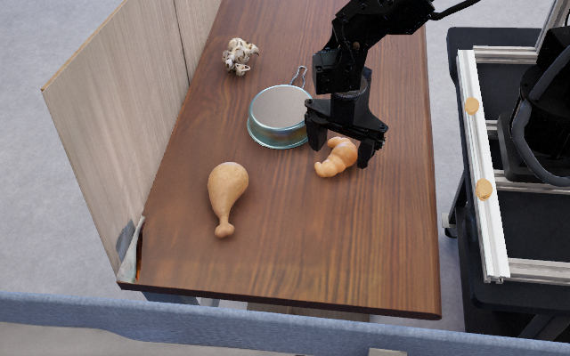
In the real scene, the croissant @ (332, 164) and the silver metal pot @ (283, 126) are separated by 0.082 m, point to point.
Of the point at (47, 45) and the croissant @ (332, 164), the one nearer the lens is the croissant @ (332, 164).
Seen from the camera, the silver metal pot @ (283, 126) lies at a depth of 0.622 m.
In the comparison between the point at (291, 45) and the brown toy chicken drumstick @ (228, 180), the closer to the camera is the brown toy chicken drumstick @ (228, 180).
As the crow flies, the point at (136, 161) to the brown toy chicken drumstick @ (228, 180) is 0.110 m.
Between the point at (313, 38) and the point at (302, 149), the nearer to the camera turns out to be the point at (302, 149).
